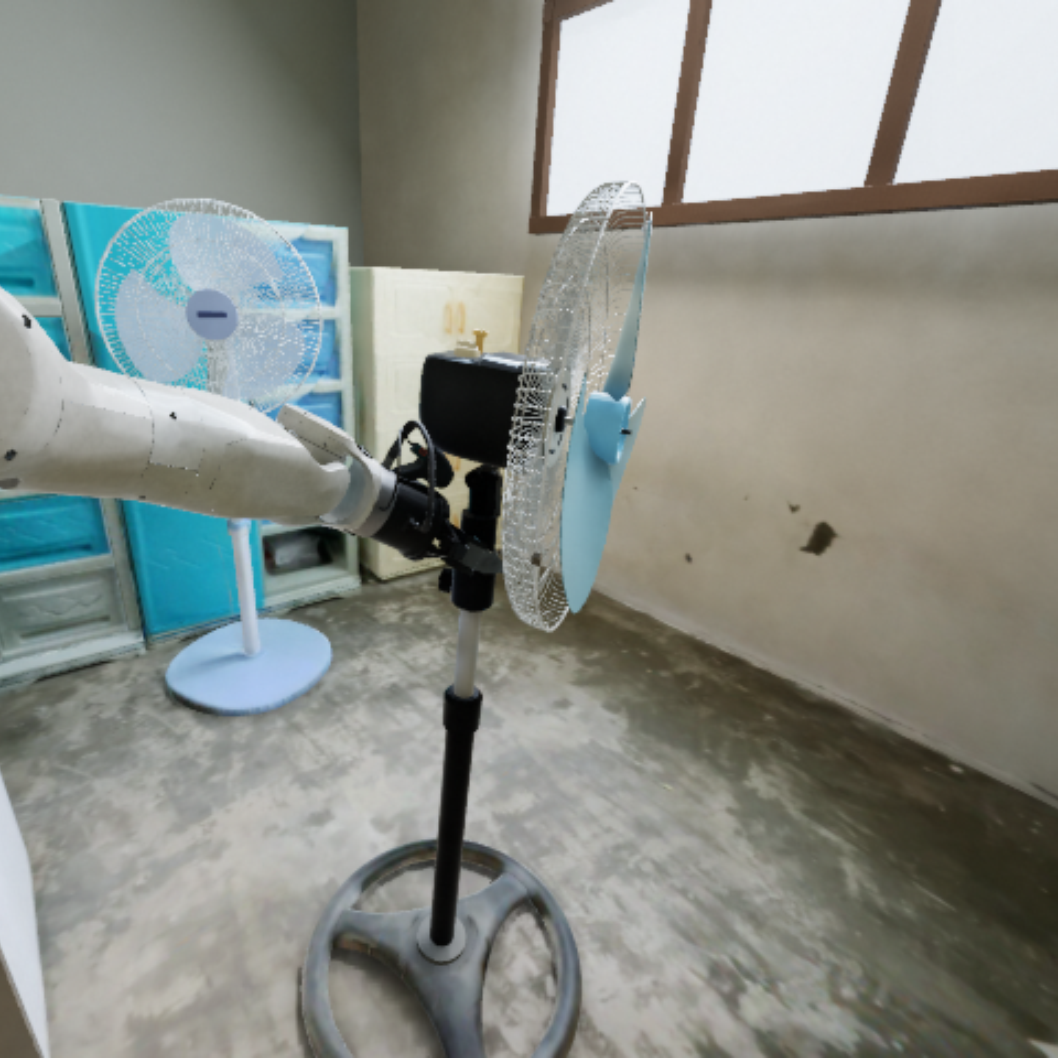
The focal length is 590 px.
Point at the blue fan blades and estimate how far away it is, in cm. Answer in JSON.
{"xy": [591, 490], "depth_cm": 59.3}
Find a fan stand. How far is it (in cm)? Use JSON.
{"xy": [446, 977], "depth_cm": 88.7}
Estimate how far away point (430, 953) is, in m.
0.908
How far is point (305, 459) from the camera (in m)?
0.485
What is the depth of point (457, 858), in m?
0.854
